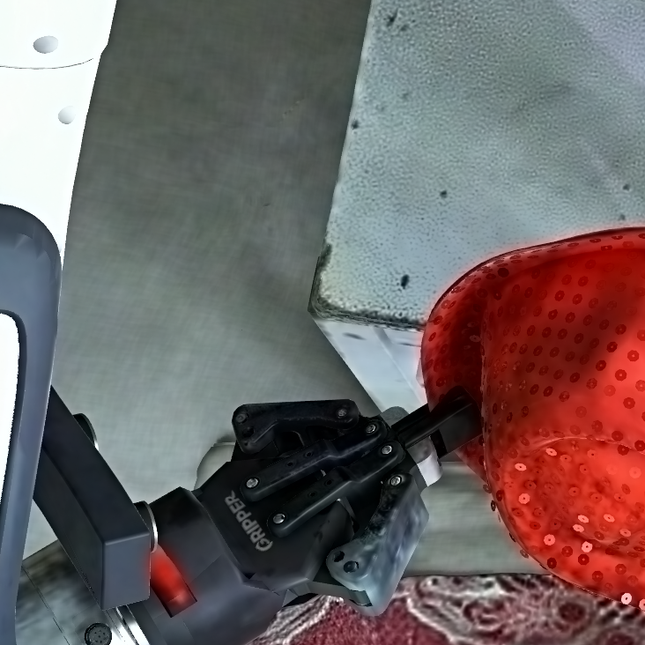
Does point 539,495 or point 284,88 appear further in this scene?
point 284,88

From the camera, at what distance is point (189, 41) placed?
1.938 m

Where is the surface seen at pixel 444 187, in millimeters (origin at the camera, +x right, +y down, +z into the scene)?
(61, -67, 1652)

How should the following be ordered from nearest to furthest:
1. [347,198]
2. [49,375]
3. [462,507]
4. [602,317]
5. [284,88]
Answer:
[49,375]
[602,317]
[347,198]
[462,507]
[284,88]

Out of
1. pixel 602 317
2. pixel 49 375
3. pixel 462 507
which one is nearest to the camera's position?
pixel 49 375

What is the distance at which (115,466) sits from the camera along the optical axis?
6.006 feet

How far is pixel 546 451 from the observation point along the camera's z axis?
1.366 metres

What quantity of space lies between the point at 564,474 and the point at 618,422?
0.048m

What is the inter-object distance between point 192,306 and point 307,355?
7.3 cm

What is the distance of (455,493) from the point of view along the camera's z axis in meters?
1.801

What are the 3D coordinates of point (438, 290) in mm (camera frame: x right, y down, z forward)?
(57, -16, 1636)

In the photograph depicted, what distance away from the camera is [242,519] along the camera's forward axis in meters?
1.429

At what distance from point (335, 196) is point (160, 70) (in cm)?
30.7

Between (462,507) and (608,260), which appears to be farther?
(462,507)

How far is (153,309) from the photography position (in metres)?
1.869

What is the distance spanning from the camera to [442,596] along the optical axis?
172.5cm

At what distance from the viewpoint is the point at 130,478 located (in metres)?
1.829

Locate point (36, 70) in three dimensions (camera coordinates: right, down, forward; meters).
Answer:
(-0.105, -0.093, 1.223)

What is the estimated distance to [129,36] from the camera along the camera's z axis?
76.85 inches

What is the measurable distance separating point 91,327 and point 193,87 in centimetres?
16.2

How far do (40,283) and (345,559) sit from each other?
0.763 feet

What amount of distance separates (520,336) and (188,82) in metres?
0.592
